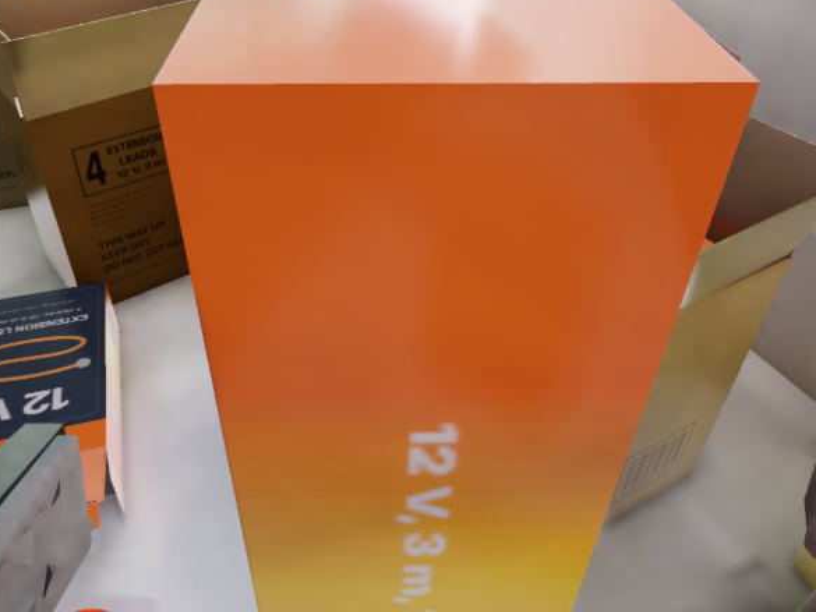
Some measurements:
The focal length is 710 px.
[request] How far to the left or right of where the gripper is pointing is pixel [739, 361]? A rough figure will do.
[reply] 9 inches right
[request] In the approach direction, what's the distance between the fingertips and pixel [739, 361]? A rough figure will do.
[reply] 13 inches
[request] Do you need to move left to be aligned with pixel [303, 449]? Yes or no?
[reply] yes
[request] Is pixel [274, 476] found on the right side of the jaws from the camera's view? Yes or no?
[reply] no
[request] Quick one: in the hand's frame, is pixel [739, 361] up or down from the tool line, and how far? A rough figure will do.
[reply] 5 inches down
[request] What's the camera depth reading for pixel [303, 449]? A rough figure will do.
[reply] 4 inches
